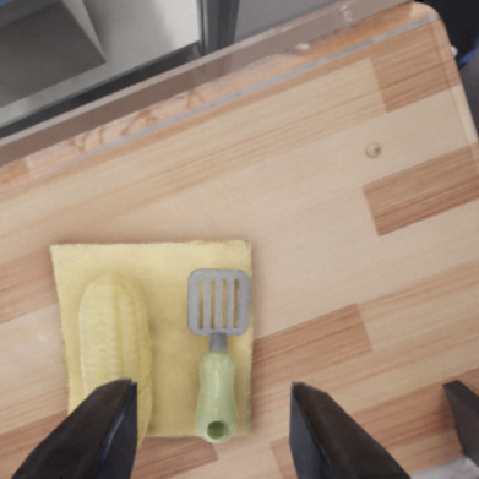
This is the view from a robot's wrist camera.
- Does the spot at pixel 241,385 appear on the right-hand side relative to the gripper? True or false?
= True.
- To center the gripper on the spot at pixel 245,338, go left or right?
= right
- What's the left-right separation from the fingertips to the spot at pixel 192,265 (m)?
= 0.010 left
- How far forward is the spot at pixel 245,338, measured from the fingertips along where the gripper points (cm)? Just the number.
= 7.4
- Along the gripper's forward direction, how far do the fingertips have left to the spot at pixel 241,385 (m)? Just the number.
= 0.072
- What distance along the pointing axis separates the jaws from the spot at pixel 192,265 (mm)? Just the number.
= 73
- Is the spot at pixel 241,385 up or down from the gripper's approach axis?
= down
